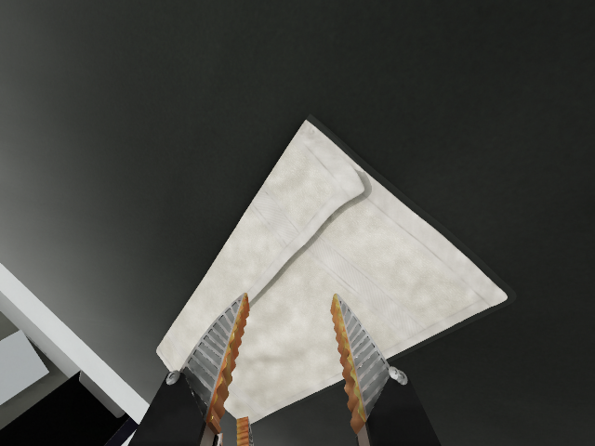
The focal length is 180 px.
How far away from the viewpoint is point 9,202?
34.9 cm

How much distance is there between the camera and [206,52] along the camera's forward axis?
15.2cm

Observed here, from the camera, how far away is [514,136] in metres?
0.110

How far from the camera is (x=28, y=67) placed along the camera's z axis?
0.730ft

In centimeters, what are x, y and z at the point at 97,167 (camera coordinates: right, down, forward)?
(-26.4, -7.3, 23.9)

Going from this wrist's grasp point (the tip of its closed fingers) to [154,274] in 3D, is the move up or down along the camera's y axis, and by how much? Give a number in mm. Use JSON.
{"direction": "down", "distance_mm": 25}

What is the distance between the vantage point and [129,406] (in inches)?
21.33

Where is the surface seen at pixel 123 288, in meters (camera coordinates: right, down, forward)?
(-0.301, 0.113, 0.314)

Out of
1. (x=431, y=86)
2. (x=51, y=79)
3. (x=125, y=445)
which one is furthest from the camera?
(x=125, y=445)

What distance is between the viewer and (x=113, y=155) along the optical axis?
8.76 inches

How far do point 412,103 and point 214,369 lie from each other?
0.185 metres

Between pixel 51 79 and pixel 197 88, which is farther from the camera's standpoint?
pixel 51 79

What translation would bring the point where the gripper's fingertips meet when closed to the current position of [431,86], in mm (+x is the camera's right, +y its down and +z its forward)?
(89, -139, 8)

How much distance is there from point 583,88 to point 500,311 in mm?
148

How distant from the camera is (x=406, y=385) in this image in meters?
0.069

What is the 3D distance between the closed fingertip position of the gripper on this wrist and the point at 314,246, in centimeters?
7.4

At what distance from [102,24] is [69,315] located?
60.2 centimetres

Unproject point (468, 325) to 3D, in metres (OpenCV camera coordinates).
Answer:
(0.143, 0.086, 0.152)

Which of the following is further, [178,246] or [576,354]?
[178,246]

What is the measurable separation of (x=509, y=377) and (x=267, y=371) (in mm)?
250

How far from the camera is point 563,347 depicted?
136 mm

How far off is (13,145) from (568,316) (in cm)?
68.5

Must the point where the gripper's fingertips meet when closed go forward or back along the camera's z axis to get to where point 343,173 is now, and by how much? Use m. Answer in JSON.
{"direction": "forward", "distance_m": 0.029}

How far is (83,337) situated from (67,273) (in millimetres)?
210

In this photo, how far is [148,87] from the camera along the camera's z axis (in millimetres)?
179

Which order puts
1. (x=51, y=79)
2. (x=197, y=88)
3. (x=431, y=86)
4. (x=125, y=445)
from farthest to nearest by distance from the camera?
(x=125, y=445) → (x=51, y=79) → (x=197, y=88) → (x=431, y=86)

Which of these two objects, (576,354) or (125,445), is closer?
(576,354)
